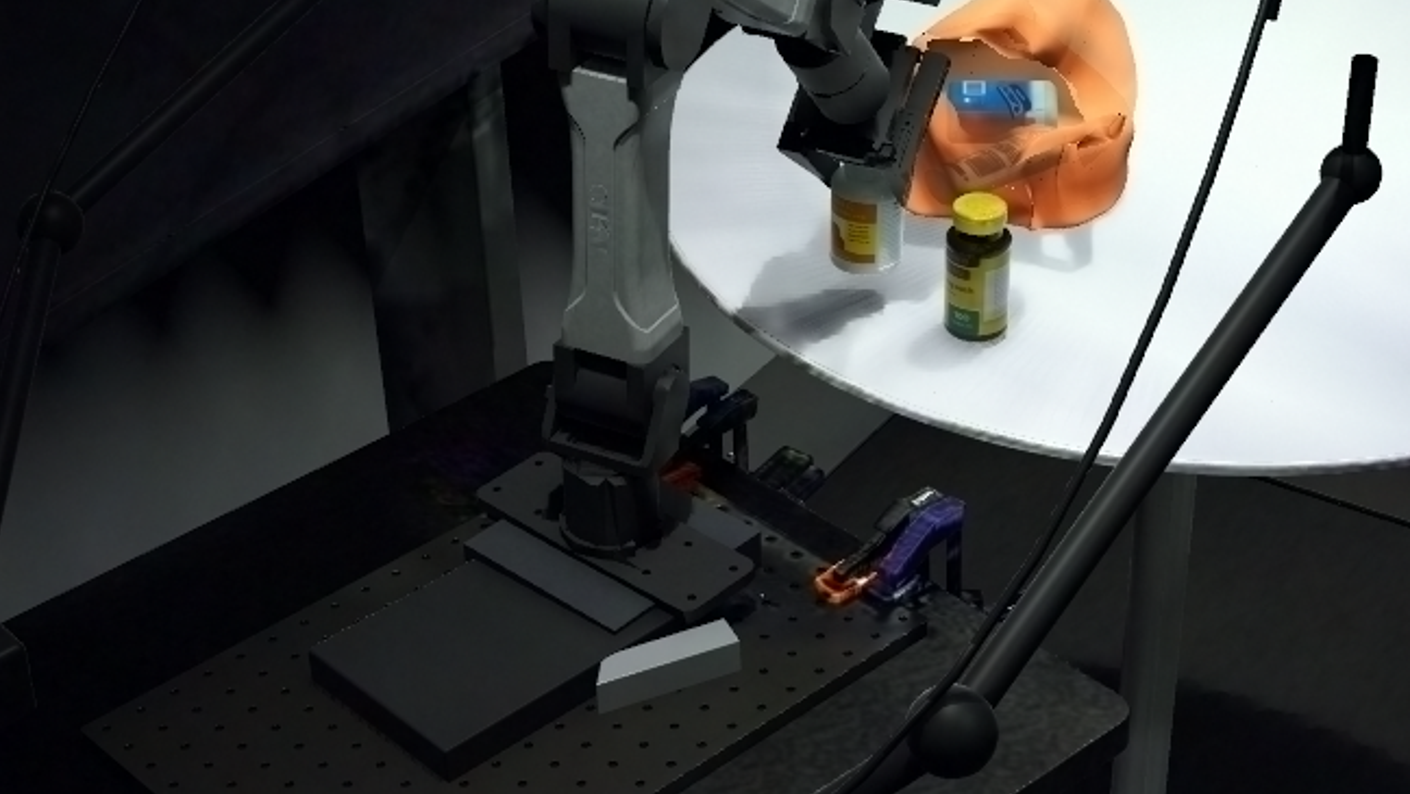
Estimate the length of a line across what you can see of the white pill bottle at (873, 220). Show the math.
Actual size: about 5.3 cm
Edges: (831, 220), (902, 220)
Apparent size = 902 - 831 = 71 px
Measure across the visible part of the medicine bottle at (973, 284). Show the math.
Actual size: about 4.8 cm
Edges: (944, 284), (1009, 286)
Apparent size = sqrt((1009 - 944)^2 + (286 - 284)^2) = 65 px
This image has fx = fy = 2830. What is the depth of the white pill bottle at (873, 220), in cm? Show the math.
Depth = focal length * actual size / apparent size = 2830 * 5.3 / 71 = 211.3 cm
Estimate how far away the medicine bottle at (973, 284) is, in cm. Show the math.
Depth = focal length * actual size / apparent size = 2830 * 4.8 / 65 = 209.0 cm
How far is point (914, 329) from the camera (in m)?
2.155
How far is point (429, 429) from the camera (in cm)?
208.7
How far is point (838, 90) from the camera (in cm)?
200.9
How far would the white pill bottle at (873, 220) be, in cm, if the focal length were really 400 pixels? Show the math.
Depth = focal length * actual size / apparent size = 400 * 5.3 / 71 = 29.9 cm
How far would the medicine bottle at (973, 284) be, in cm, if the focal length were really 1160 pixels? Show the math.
Depth = focal length * actual size / apparent size = 1160 * 4.8 / 65 = 85.7 cm
